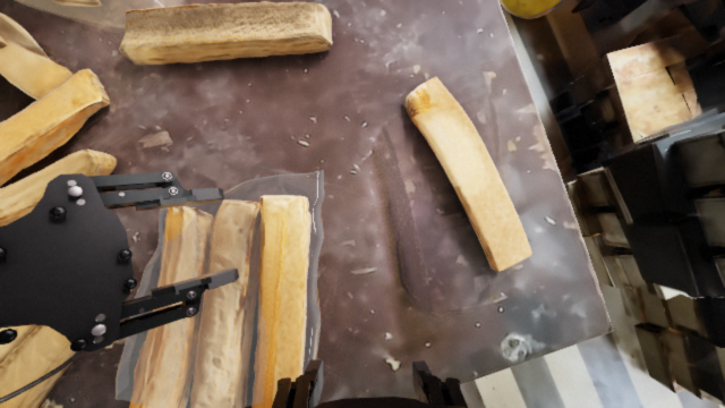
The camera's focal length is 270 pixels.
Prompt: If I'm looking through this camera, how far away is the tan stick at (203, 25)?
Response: From the viewpoint of this photo, the tan stick at (203, 25) is 23.7 centimetres away.

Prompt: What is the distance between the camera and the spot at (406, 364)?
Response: Seen from the camera, the spot at (406, 364) lies at a depth of 25.1 centimetres.

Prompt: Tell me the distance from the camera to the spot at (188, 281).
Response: The spot at (188, 281) sits 16.7 centimetres from the camera.

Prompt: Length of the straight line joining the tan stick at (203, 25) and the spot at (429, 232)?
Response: The tan stick at (203, 25) and the spot at (429, 232) sit about 27.7 centimetres from each other.

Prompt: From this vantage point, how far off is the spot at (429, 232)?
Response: The image puts the spot at (429, 232) at a depth of 25.7 centimetres.

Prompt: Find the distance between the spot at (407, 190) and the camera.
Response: Seen from the camera, the spot at (407, 190) lies at a depth of 25.8 centimetres.

